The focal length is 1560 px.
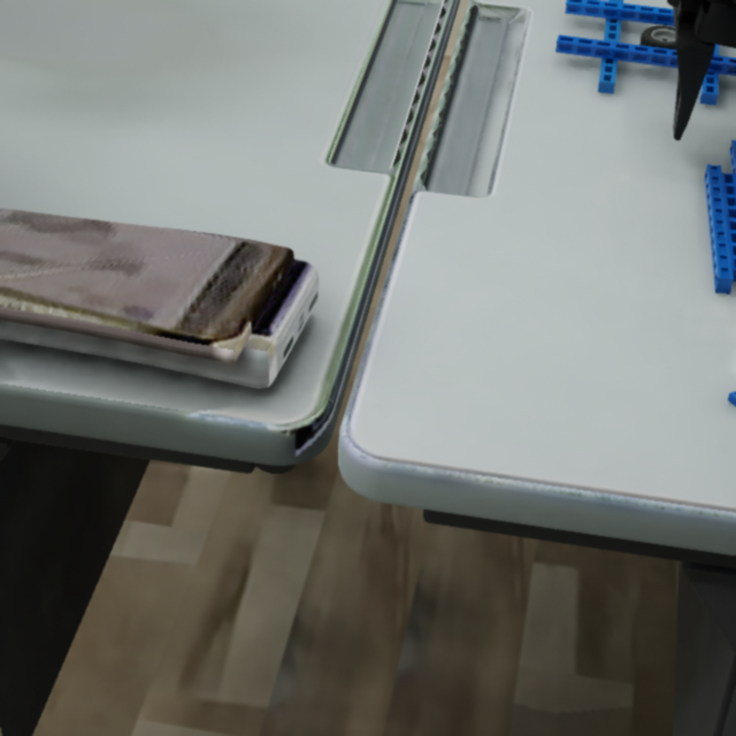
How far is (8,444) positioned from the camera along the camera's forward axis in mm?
779

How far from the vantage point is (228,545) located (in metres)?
1.519

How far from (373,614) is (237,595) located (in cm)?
12.9

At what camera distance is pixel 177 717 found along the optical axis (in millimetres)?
1354

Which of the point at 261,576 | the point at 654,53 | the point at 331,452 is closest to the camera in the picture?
the point at 654,53

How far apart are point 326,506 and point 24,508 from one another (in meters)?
0.651

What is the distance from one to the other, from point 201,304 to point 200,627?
2.563 feet

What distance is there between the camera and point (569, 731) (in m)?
1.357

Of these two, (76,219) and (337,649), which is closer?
(76,219)

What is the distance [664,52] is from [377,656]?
66.2 centimetres

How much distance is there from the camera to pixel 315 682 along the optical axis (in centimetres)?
139.0

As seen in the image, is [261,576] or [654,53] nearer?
[654,53]

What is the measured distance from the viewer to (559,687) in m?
1.396

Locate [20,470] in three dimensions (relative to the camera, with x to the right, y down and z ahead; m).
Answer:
(-0.205, 0.061, 0.921)

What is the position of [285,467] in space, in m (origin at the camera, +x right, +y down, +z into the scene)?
(-0.084, 0.101, 1.594)

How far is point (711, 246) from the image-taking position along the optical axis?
82.4cm

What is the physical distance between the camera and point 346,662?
1.409 metres
